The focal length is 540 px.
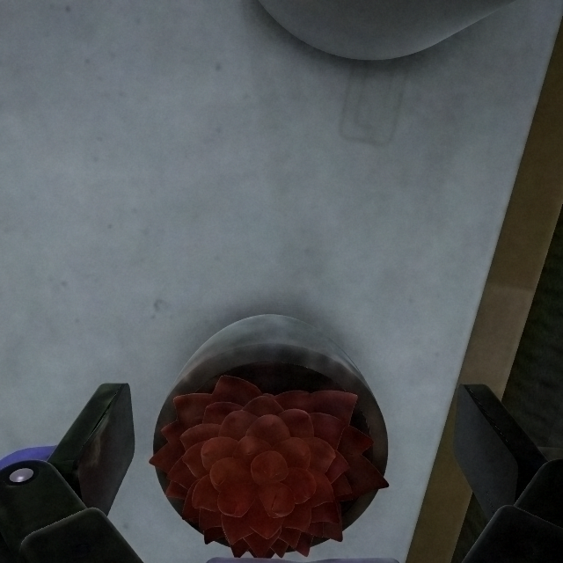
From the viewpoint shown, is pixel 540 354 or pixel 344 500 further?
pixel 540 354

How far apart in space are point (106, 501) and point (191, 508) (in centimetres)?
2.1

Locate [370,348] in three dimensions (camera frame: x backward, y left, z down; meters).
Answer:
(-0.189, -0.031, 0.024)

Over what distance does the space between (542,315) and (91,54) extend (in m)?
0.243

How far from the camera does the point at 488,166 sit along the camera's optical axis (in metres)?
0.174

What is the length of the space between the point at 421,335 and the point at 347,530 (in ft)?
0.271

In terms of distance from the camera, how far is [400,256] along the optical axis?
18.1cm

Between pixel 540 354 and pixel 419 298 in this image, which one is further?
pixel 540 354

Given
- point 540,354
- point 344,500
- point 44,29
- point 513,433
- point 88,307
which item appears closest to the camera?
point 513,433

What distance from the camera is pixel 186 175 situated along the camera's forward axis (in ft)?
0.567

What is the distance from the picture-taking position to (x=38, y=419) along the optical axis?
192 millimetres

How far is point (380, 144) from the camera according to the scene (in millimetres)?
172

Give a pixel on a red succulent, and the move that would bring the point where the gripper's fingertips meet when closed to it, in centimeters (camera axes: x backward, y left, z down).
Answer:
[269,449], offset (3.1, 0.6, 0.8)

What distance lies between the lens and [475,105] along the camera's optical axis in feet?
0.555

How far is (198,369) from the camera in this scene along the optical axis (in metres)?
0.133

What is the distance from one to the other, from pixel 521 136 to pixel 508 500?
11.4cm

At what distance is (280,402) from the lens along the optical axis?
133 millimetres

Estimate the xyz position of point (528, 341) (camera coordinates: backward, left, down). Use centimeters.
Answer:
(-28.9, -13.3, 3.2)
